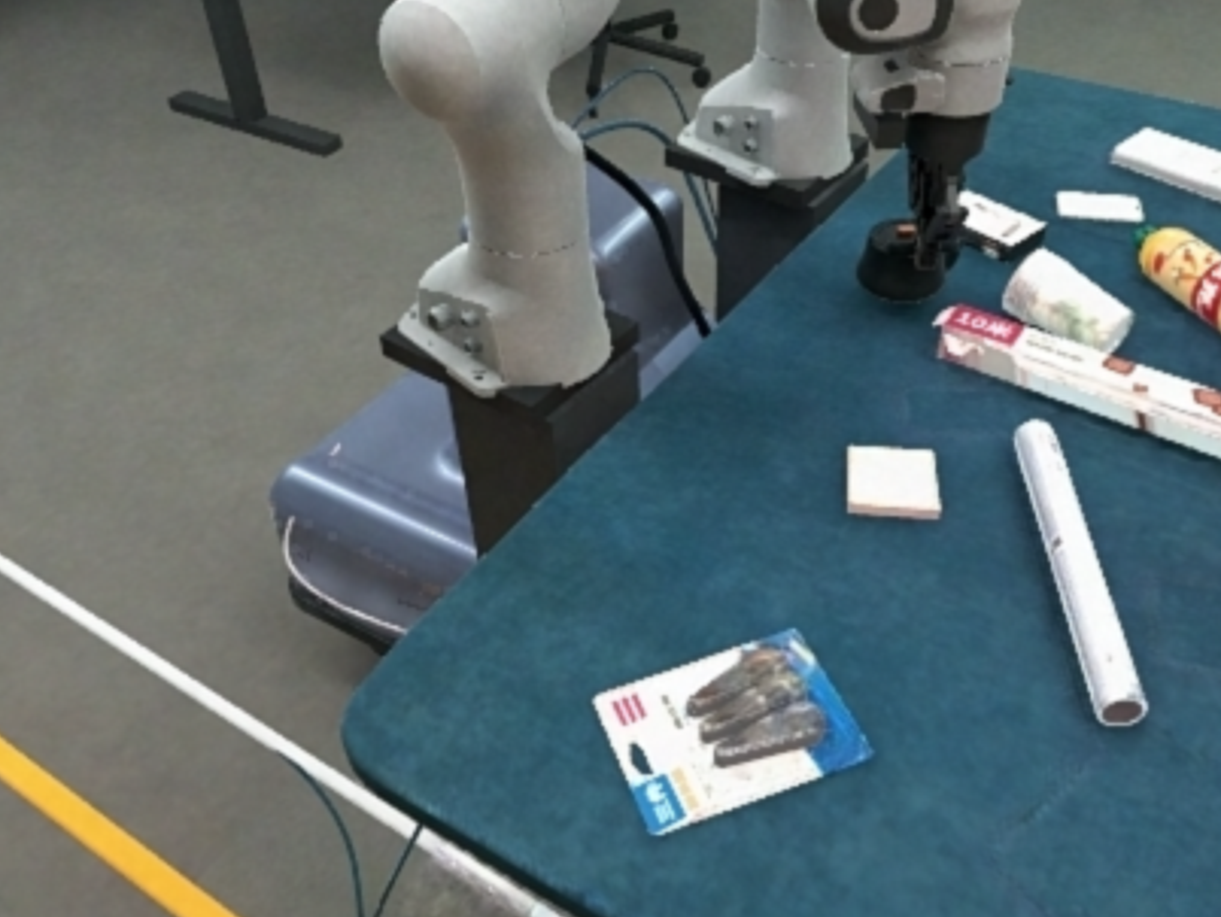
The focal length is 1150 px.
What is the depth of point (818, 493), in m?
1.021
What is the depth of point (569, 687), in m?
0.867
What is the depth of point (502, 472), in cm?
120.4
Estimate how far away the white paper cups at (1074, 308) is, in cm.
115.9
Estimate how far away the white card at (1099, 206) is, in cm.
135.5
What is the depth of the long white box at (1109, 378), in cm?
107.1
